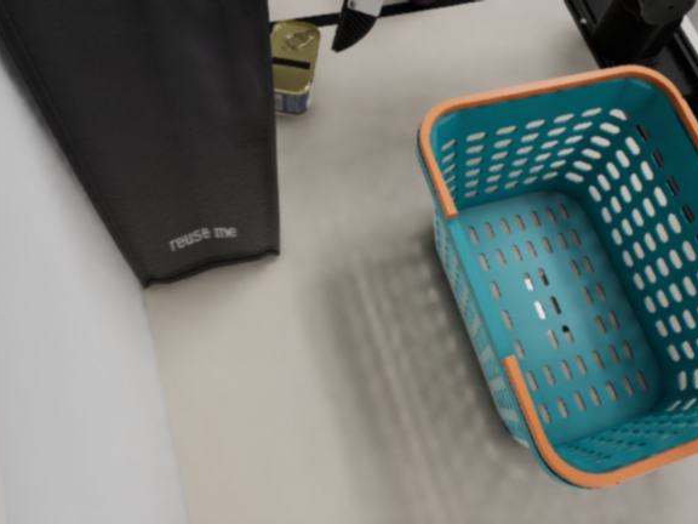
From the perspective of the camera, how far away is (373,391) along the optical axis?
0.626m

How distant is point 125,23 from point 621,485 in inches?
22.83

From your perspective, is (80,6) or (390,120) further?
(390,120)

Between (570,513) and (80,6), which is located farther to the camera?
(570,513)

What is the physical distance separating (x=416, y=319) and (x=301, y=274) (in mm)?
129

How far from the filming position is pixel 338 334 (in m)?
0.646

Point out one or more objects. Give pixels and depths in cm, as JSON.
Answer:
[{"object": "teal basket", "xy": [513, 396], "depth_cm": 47.5}]

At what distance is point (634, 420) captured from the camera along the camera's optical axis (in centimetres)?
61.9

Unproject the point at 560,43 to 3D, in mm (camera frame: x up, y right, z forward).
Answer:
(288, 279, 821)

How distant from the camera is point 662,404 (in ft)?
2.061

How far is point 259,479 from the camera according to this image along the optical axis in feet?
1.928

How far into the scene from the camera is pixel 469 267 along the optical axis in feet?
1.671

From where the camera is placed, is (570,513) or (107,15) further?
(570,513)

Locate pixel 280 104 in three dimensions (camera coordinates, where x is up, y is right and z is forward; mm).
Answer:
(176, -76, 722)

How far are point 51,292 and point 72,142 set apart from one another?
0.135 m

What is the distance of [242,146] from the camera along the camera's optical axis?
0.474 metres

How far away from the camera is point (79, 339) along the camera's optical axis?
355mm

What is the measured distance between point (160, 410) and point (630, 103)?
0.531m
